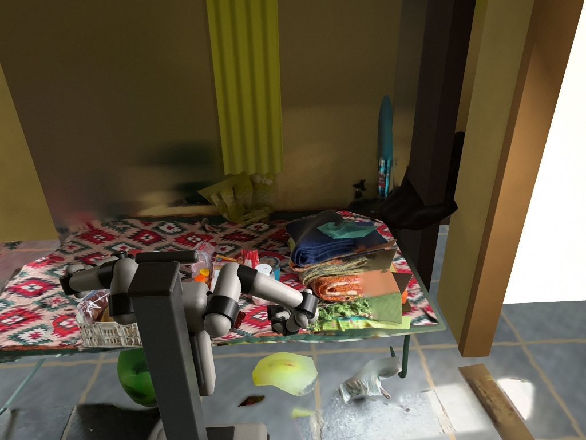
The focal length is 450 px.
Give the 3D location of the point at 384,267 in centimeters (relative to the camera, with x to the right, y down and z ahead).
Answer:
(41.4, 21.3, 202.8)

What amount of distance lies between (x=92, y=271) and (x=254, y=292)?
1.674ft

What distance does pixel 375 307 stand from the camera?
1935mm

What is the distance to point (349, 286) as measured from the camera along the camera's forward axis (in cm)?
197.8

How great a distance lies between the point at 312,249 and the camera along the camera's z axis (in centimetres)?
207.9

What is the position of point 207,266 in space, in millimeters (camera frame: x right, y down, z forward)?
(-434, 237, 2283)

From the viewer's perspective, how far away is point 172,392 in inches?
51.15

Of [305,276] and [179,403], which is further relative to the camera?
[305,276]

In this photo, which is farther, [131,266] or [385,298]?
[385,298]

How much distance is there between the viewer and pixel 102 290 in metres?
2.00

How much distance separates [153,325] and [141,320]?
3.3 cm

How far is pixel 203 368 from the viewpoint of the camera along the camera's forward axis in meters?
1.45

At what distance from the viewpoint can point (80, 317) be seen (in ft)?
6.10

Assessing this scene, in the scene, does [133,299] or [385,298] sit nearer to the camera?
[133,299]

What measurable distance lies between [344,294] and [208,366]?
73.2 cm

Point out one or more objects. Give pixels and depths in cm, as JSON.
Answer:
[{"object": "folded orange blanket", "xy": [349, 287], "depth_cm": 197.7}, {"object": "teal cloth", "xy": [329, 231], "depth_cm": 215.1}, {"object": "folded navy blanket", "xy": [318, 252], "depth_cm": 208.3}, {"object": "white plastic basket", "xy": [103, 333], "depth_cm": 186.8}]

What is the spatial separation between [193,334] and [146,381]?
915 millimetres

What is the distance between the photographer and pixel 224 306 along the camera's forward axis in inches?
52.11
